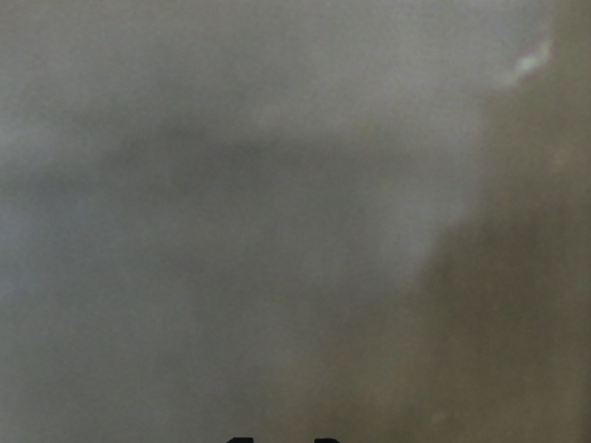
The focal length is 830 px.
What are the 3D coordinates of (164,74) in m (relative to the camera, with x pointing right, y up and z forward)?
(-0.026, 0.029, 0.165)

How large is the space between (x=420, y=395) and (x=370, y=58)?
7.4cm

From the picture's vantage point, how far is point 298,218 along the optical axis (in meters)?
0.172

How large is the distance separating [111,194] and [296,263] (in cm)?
4.1

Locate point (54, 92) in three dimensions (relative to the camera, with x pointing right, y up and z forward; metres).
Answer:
(-0.048, 0.026, 0.165)

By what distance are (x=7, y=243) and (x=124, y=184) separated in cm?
2.8

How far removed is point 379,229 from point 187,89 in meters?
0.049

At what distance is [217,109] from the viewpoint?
0.167 meters

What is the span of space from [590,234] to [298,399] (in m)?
0.071

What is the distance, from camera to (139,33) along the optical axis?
0.163 m

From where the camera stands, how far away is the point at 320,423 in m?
0.183

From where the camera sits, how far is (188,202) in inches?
6.73

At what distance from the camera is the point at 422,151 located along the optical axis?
17.0 centimetres

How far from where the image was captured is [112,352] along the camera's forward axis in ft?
0.582

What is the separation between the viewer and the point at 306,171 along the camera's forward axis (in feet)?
0.559

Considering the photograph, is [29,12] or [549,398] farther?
[549,398]

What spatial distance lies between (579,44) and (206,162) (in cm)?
7.8

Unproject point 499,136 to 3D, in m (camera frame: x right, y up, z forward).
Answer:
(0.042, 0.017, 0.170)

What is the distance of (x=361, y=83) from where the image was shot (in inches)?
6.57
